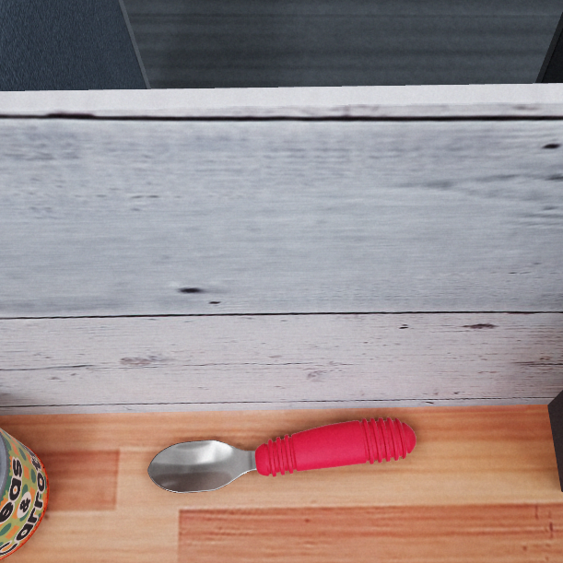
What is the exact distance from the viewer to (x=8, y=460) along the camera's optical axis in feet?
1.01

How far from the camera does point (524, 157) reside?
0.576 feet

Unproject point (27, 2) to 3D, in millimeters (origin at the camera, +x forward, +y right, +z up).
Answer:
(772, -272, 299)

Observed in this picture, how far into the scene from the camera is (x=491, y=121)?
16.4cm

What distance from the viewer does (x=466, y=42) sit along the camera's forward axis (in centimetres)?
151.7

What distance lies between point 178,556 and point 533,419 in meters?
0.20

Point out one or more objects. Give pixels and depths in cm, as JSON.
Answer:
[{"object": "utensil", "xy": [218, 463], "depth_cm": 35.3}]

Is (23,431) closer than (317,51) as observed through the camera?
Yes

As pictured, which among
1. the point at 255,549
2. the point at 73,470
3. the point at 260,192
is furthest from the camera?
the point at 73,470

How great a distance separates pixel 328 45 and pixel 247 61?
0.18 meters

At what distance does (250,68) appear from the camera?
1510 millimetres

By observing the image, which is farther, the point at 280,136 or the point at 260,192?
the point at 260,192

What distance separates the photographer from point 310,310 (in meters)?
0.26

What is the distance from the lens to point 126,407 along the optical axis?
14.35 inches

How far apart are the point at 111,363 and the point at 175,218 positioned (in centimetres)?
12.6

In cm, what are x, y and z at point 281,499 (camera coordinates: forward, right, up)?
(34.5, 0.0, -11.4)

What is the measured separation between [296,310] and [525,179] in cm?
10.3

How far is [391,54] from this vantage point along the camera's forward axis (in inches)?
59.47
